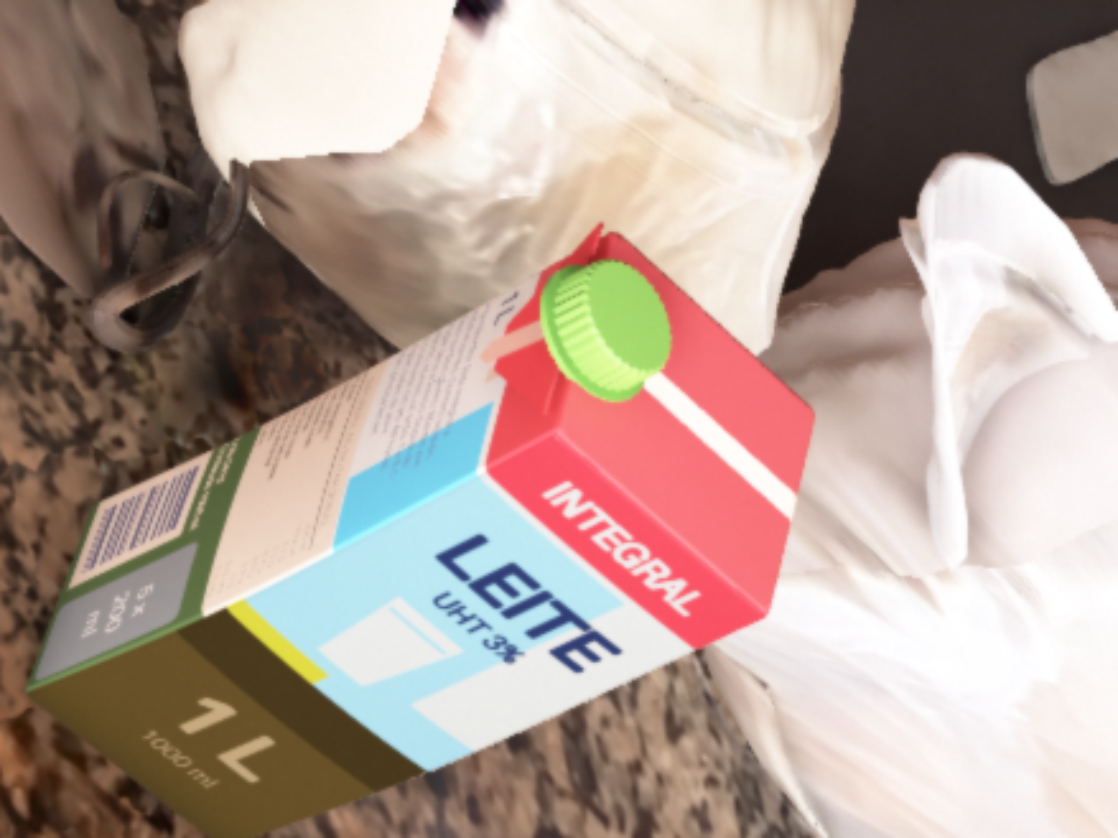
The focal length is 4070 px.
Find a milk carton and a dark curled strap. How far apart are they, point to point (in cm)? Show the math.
Milk carton: at (215, 584), depth ≈ 106.8 cm
Dark curled strap: at (179, 266), depth ≈ 118.2 cm
Difference in the image plane ≈ 9.1 cm
Depth difference = 118.2 - 106.8 = 11.4 cm
Distance = sqrt(difference in the image plane^2 + depth difference^2) = sqrt(9.1^2 + 11.4^2) = 14.6 cm
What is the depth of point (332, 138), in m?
1.160
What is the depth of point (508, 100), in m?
1.143
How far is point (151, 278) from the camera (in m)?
1.178
